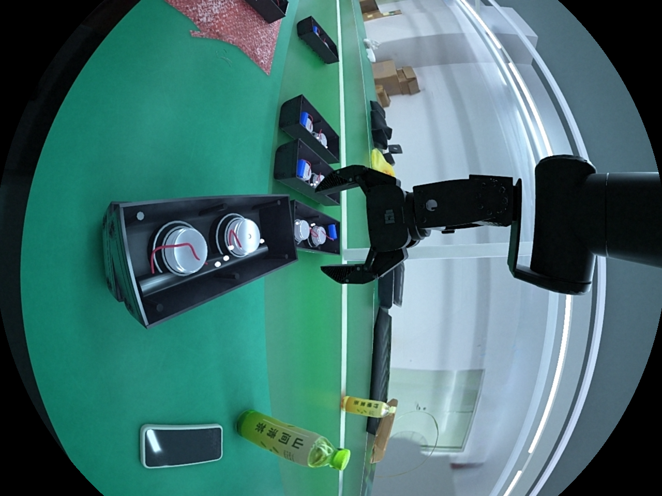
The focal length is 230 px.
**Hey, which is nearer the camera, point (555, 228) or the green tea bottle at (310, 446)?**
Going with point (555, 228).

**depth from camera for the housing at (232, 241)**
Roughly 9.6 inches from the viewpoint.

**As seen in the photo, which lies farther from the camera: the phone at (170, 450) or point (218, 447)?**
I'd go with point (218, 447).

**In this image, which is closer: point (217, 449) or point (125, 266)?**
Going with point (125, 266).

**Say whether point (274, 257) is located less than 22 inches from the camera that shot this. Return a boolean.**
true

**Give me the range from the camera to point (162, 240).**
That's 7.0 inches.

